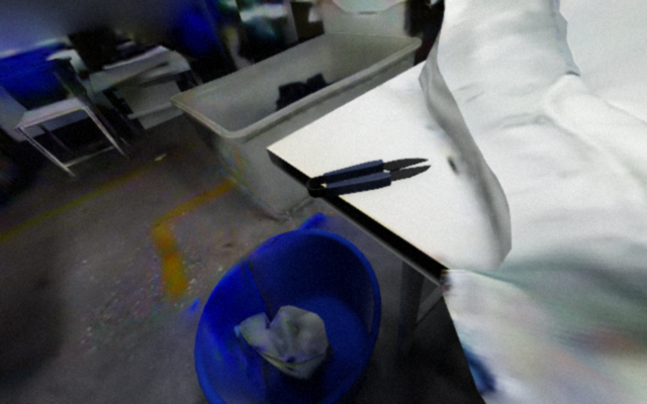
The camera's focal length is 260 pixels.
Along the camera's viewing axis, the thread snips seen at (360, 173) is 22.7 centimeters out.
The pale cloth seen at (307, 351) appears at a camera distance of 70.4 centimeters.
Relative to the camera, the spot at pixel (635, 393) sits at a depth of 8.8 centimeters.
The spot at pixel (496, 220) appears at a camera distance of 16.7 centimeters.
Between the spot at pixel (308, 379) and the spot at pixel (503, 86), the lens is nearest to the spot at pixel (503, 86).
